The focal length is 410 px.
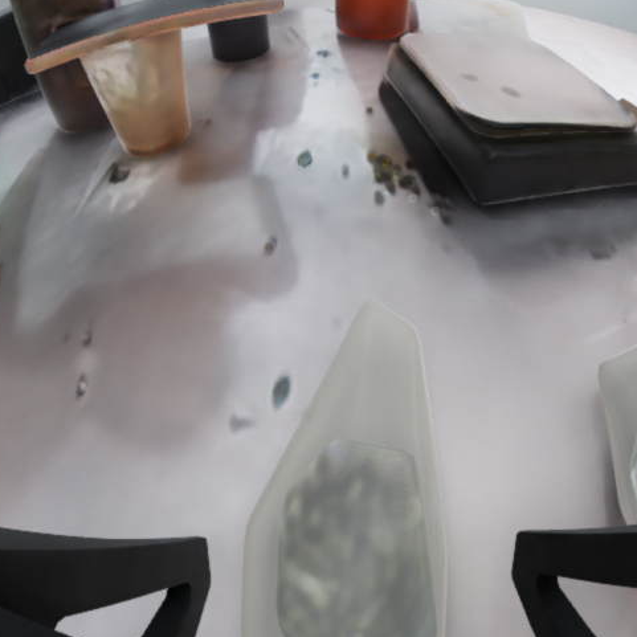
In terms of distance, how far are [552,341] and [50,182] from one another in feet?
1.105

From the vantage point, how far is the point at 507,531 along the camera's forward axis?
126mm

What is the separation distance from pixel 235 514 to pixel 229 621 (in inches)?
1.58

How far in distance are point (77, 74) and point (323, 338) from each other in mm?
282

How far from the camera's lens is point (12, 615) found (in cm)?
1.9

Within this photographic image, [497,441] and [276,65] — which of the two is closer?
[497,441]

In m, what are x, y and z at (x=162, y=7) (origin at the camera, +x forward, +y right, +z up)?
(0.193, -0.100, 0.190)

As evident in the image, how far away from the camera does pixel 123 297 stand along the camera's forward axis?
0.191 m

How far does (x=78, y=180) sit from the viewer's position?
250 mm

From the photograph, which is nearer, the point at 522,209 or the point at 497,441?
the point at 497,441

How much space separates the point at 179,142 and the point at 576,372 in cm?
27.6

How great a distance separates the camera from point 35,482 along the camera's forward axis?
140 millimetres

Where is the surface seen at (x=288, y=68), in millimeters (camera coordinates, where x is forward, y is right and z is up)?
(328, -30, 226)

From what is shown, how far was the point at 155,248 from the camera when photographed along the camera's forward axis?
20.8 cm

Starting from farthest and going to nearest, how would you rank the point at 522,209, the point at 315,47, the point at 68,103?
the point at 315,47
the point at 68,103
the point at 522,209

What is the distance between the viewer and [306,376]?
6.49 inches

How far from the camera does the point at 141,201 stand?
23.0 cm
